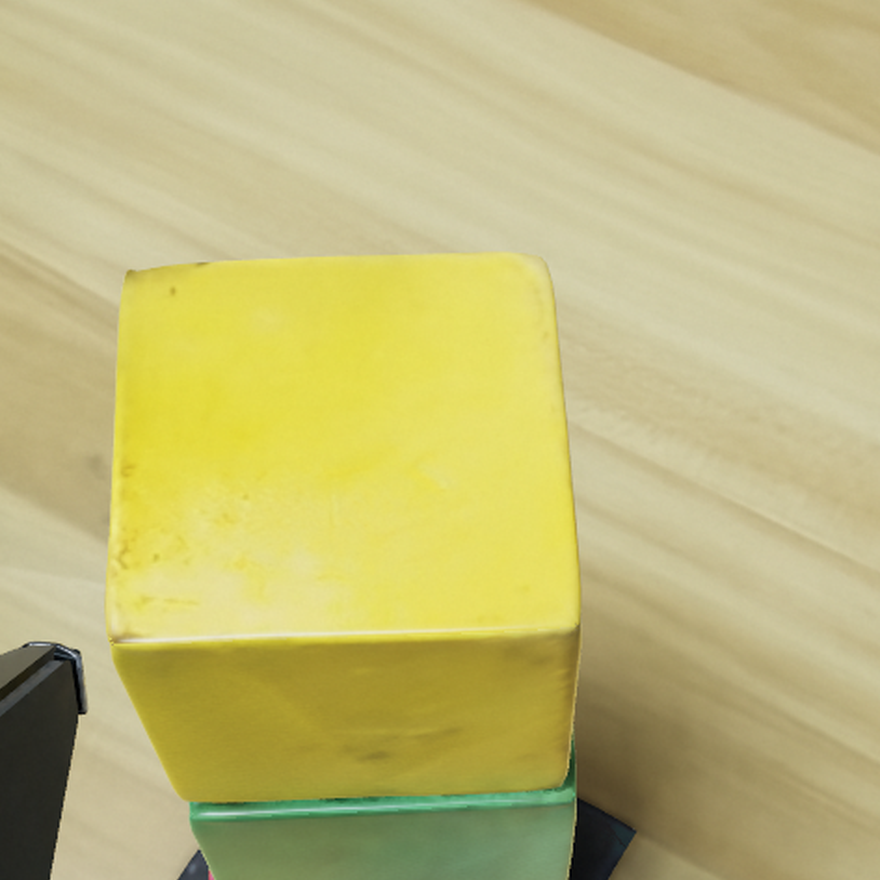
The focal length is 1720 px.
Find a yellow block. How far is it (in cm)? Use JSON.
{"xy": [319, 601], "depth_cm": 13.8}
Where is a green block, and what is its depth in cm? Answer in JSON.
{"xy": [449, 853], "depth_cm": 18.4}
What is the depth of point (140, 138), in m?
0.315
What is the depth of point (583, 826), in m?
0.253
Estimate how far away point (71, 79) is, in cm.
32.2
